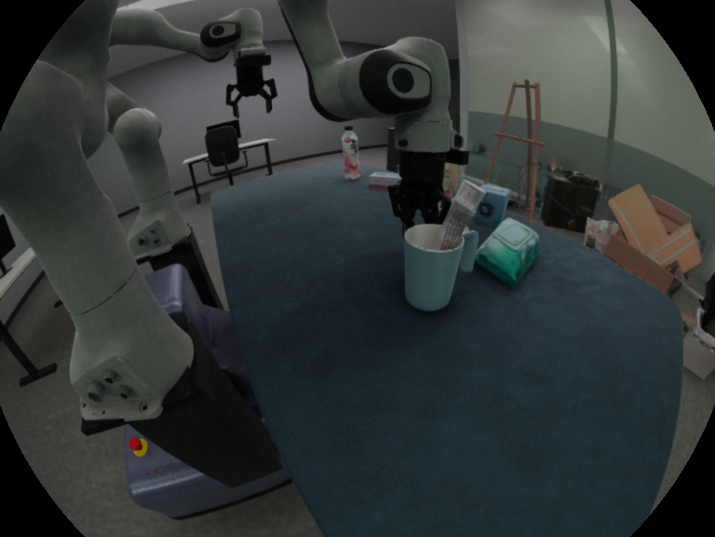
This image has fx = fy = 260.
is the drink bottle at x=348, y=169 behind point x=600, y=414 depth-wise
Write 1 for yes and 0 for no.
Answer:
1
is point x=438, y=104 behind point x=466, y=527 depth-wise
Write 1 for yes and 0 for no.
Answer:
1
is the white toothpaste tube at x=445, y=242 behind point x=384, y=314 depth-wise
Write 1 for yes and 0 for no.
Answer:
0
